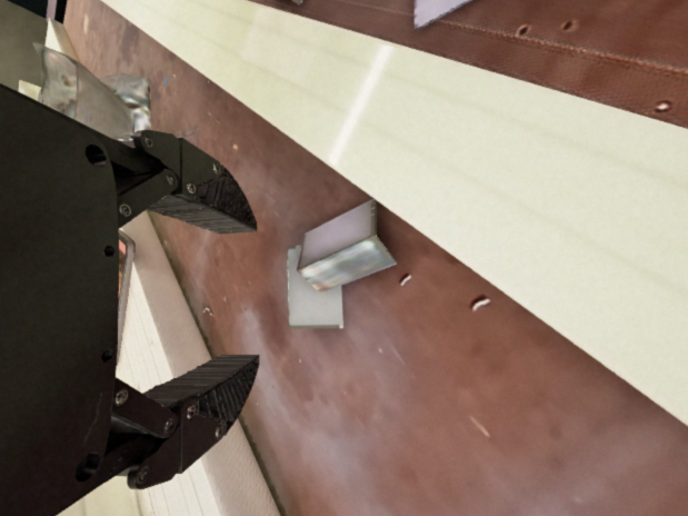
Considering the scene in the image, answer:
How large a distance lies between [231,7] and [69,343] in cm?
28.1

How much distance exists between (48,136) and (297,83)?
0.150 metres

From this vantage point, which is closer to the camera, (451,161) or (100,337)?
(100,337)

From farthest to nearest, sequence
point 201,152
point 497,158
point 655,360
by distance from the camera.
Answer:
point 201,152, point 497,158, point 655,360

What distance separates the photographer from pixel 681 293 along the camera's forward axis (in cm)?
7.9

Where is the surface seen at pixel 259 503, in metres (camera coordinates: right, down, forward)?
(-0.064, 0.186, 0.222)

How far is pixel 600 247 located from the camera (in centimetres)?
9.0

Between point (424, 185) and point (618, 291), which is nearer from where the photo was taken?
point (618, 291)

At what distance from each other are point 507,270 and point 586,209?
29mm

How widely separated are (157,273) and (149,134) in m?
0.300

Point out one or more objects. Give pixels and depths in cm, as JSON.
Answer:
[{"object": "metal bracket", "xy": [346, 259], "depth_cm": 17.5}, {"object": "long cream-white beam", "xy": [492, 162], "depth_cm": 10.9}]

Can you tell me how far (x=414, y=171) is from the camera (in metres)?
0.129

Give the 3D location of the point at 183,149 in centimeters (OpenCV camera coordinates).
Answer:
(-6.6, -4.4, 12.0)

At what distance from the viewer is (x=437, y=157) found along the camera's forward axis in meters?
0.123

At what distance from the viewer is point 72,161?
6.3 cm

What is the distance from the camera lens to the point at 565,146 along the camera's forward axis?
9.6 centimetres

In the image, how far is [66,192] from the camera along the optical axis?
0.061 metres

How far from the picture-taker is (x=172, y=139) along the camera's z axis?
114mm
